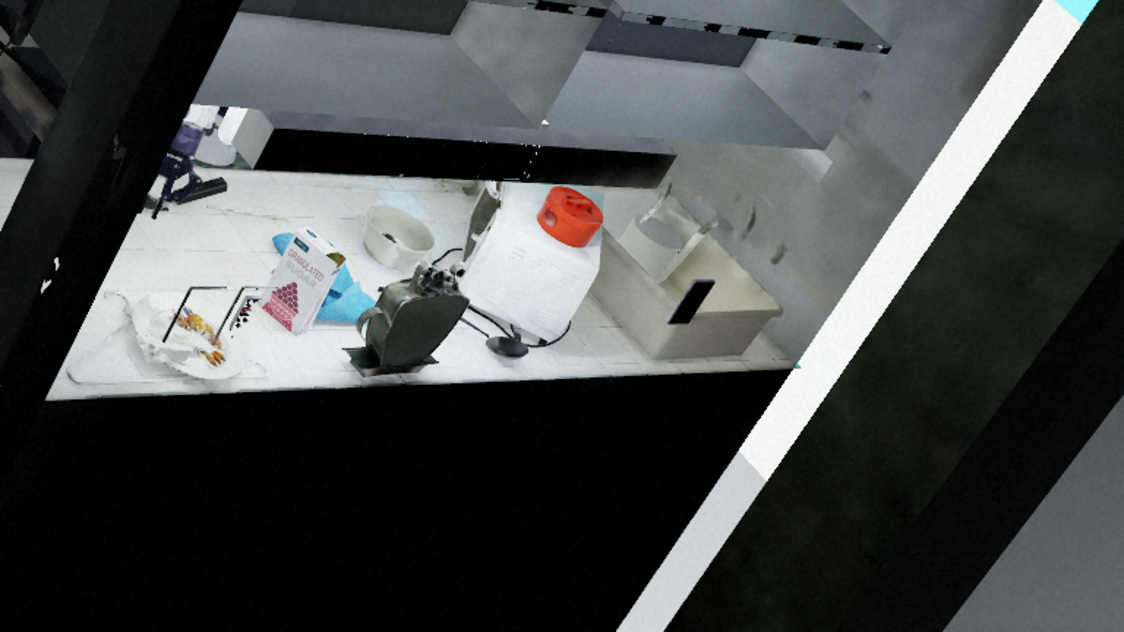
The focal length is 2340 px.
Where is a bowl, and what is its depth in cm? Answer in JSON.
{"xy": [384, 226], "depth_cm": 456.4}
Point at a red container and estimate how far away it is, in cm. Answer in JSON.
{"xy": [565, 205], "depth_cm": 446.9}
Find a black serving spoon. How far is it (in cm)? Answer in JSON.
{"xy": [514, 345], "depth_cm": 443.7}
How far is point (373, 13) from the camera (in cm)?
392.7
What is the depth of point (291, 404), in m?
4.023
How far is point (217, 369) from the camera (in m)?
3.892
